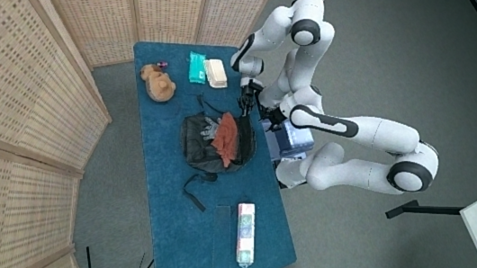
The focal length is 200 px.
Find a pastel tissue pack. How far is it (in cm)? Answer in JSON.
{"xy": [247, 231], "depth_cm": 103.3}
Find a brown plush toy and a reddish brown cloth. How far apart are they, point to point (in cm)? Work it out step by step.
Brown plush toy: pixel (160, 87), depth ≈ 103.1 cm
Reddish brown cloth: pixel (225, 134), depth ≈ 112.6 cm
Offset in the image plane ≈ 40.3 cm
Depth offset = 112.6 - 103.1 = 9.5 cm
Total distance = sqrt(offset in the image plane^2 + depth offset^2) = sqrt(40.3^2 + 9.5^2) = 41.4 cm
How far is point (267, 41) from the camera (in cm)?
86.9
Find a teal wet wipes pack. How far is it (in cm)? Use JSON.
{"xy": [200, 74], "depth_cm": 122.2}
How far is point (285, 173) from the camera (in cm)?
115.5
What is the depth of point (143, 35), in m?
1.64
